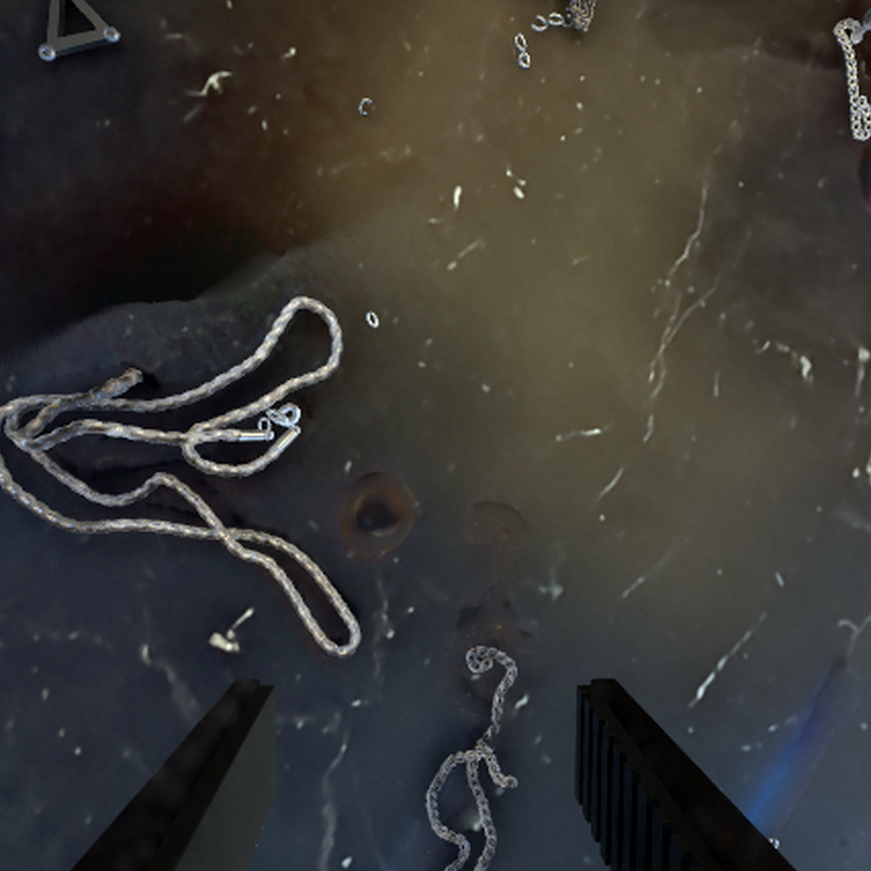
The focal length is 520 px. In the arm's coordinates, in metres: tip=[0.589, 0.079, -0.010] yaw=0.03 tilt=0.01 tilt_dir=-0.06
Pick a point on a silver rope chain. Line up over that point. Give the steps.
Silver rope chain: at (101, 395)
Where the gripper would land: (420, 620)
Error right in the picture ≈ -0.076 m
Error up in the picture ≈ 0.063 m
Picture right, in the arm's axes = (cos(yaw), sin(yaw)) = (cos(0.03), sin(0.03)) = (1.000, 0.030)
Picture up, in the arm's axes = (-sin(yaw), cos(yaw)) = (-0.030, 1.000)
Move = error right × picture right + error up × picture up = -0.076 × (1.000, 0.030) + 0.063 × (-0.030, 1.000) = (-0.078, 0.061) m
Goal = tip + move = (0.589, 0.079) + (-0.078, 0.061) = (0.511, 0.140) m
Length of the move = √((-0.078)² + 0.061²) = 0.099 m
Lined up before moving (within 0.02 m)? 0.099 ≥ 0.02, so no
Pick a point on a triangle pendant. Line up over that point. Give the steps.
Triangle pendant: at (58, 37)
Where the gripper would land: (420, 620)
Error right in the picture ≈ -0.096 m
Error up in the picture ≈ 0.159 m
Picture right, in the arm's axes = (cos(yaw), sin(yaw)) = (cos(0.03), sin(0.03)) = (1.000, 0.030)
Picture up, in the arm's axes = (-sin(yaw), cos(yaw)) = (-0.030, 1.000)
Move = error right × picture right + error up × picture up = -0.096 × (1.000, 0.030) + 0.159 × (-0.030, 1.000) = (-0.101, 0.156) m
Goal = tip + move = (0.589, 0.079) + (-0.101, 0.156) = (0.488, 0.235) m
Length of the move = √((-0.101)² + 0.156²) = 0.186 m
Lined up before moving (within 0.02 m)? 0.186 ≥ 0.02, so no
